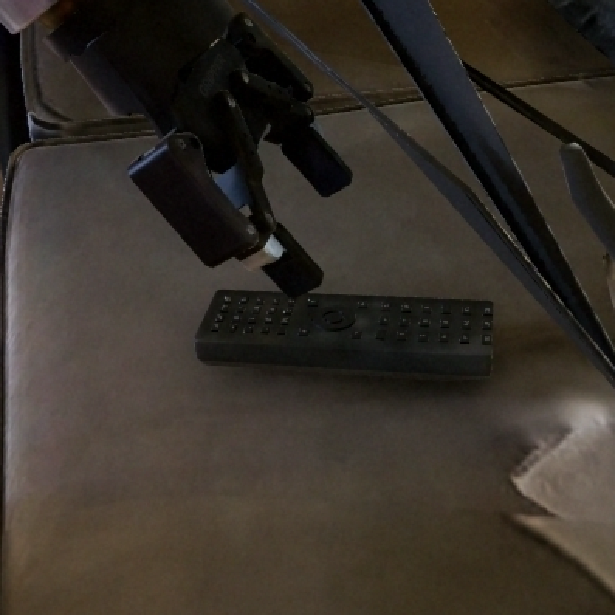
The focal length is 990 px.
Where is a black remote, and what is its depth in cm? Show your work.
Pixel: (439, 332)
Edge pixels: (198, 329), (492, 341)
Size in pixels = √((492 - 198)² + (341 - 329)²) = 294 px
Real size ≈ 15.8 cm
Depth = focal length × real size / size in pixels = 990 × 15.8 / 294 = 53.2 cm
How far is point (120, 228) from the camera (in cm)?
66.7
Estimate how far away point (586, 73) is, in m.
0.873
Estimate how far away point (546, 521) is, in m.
0.491
